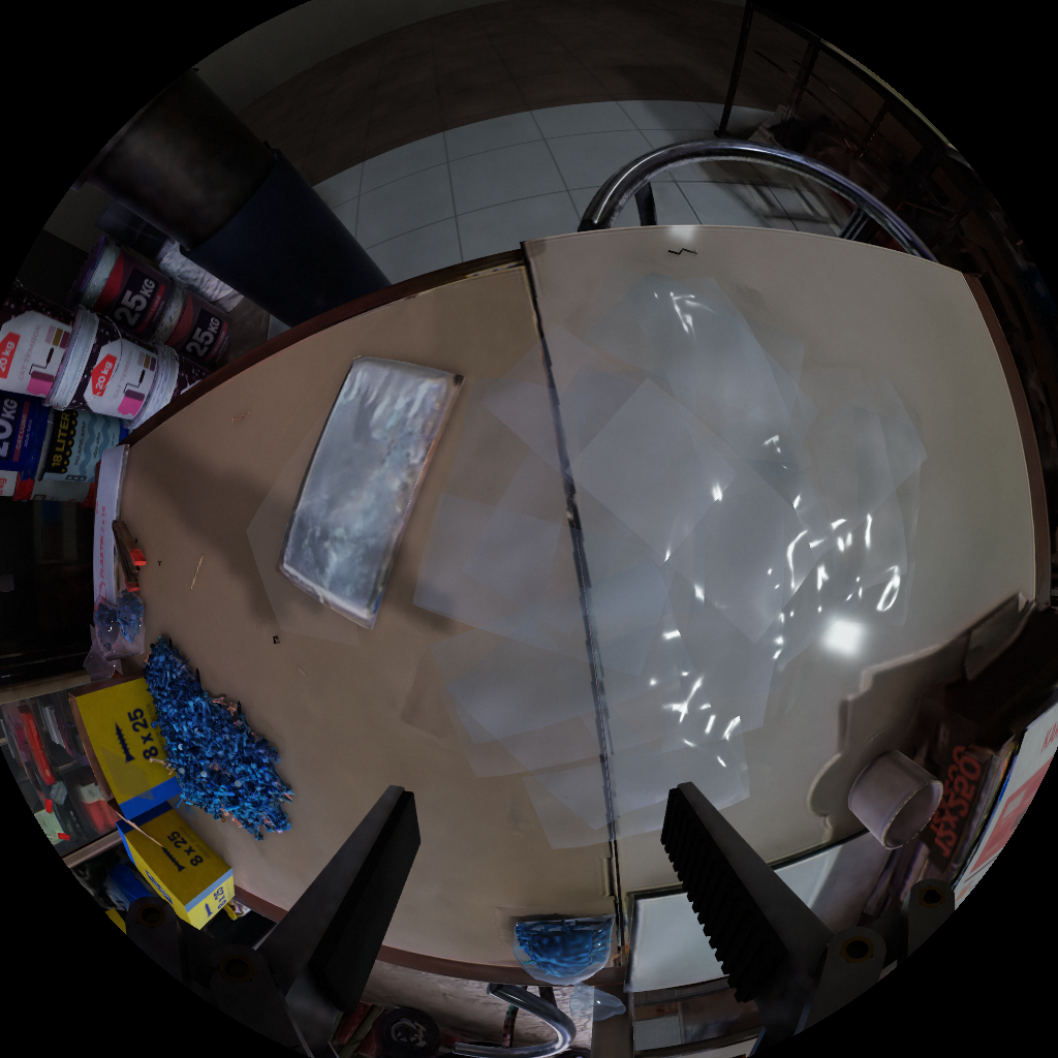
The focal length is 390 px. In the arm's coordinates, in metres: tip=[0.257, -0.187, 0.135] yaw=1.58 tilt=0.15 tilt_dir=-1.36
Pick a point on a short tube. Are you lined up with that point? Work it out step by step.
Short tube: pixel (873, 792)
Spot straight below the gripper: (564, 684)
Error right in the picture: about 0.227 m
Error up in the picture: about -0.101 m
Picture right, in the arm's axes = (cos(yaw), sin(yaw)) = (cos(1.58), sin(1.58)) = (-0.009, 1.000)
Picture up, in the arm's axes = (-sin(yaw), cos(yaw)) = (-1.000, -0.009)
Move = error right * picture right + error up * picture up = 0.227 * (-0.009, 1.000) + (-0.101) * (-1.000, -0.009) = (0.099, 0.228) m
New position = tip + move = (0.257, -0.187) + (0.099, 0.228) = (0.356, 0.041) m
Distance to move = sqrt(0.099^2 + 0.228^2) = 0.249 m
Lined up (within 0.02 m)? 0.249 >= 0.02, so no
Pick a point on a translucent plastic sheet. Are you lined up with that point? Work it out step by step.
Translucent plastic sheet: pixel (650, 454)
Spot straight below the gripper: (564, 684)
Error right in the picture: about 0.045 m
Error up in the picture: about 0.124 m
Picture right, in the arm's axes = (cos(yaw), sin(yaw)) = (cos(1.58), sin(1.58)) = (-0.009, 1.000)
Picture up, in the arm's axes = (-sin(yaw), cos(yaw)) = (-1.000, -0.009)
Move = error right * picture right + error up * picture up = 0.045 * (-0.009, 1.000) + 0.124 * (-1.000, -0.009) = (-0.124, 0.044) m
New position = tip + move = (0.257, -0.187) + (-0.124, 0.044) = (0.133, -0.143) m
Distance to move = sqrt((-0.124)^2 + 0.044^2) = 0.132 m
Lined up (within 0.02 m)? 0.132 >= 0.02, so no
